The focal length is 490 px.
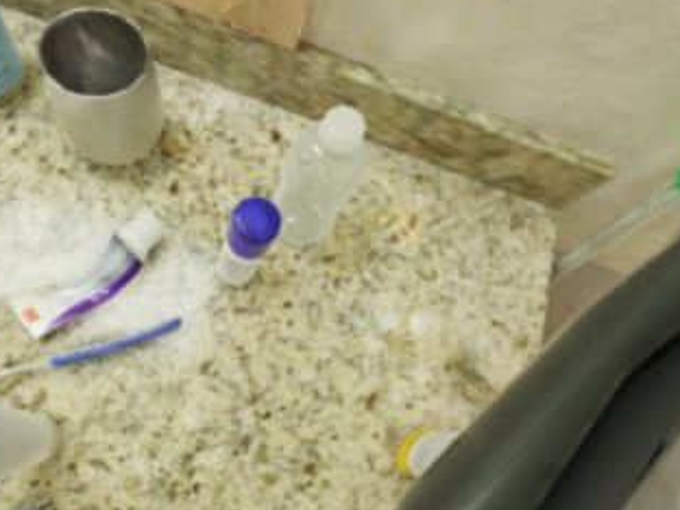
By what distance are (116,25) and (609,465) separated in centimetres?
44.2

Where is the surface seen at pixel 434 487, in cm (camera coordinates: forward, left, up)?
(1.8, -0.3, -0.9)

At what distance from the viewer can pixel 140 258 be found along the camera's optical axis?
39.9 cm

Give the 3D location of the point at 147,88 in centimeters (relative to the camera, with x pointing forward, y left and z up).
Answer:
(36.6, 15.0, 12.6)

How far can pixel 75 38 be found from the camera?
14.76 inches

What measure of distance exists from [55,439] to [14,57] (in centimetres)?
32.8

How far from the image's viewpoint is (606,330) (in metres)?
0.020

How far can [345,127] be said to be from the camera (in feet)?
1.064

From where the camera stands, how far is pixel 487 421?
2.0 centimetres

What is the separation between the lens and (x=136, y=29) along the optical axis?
36.7cm

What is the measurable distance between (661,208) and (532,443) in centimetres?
49.3

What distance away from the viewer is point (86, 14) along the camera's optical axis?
361mm

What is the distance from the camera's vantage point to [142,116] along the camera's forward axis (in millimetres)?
380
